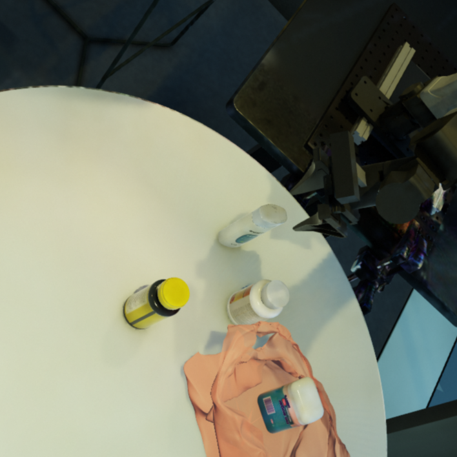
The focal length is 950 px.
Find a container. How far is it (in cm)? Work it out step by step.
Pixel: (300, 409)
Opposite edges: (283, 385), (297, 426)
Size in the image = √((297 − 283)² + (426 − 385)²) = 43 px
Actual size ≈ 5.9 cm
Distance = focal length × actual size / size in the image = 950 × 5.9 / 43 = 130.3 cm
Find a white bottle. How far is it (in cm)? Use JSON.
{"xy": [231, 238], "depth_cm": 141.8}
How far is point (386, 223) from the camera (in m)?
1.710
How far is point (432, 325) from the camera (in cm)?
315.3
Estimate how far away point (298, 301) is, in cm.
148.9
